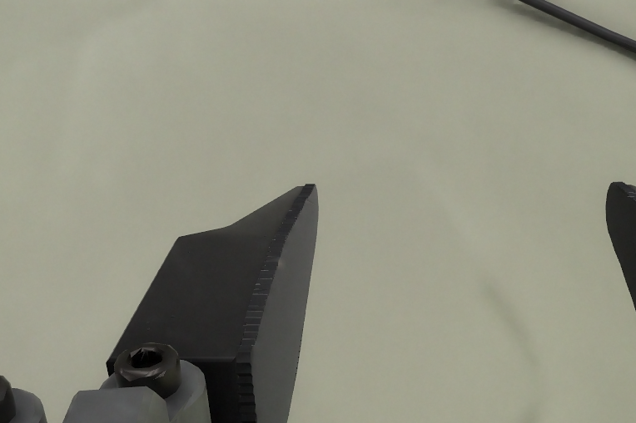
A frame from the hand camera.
vertical aim offset for the spot at 104,238, gripper frame ... 6 cm down
vertical aim offset for the spot at 575,215, gripper frame ... 6 cm down
the spot at 104,238 sideways correction ... 11 cm left
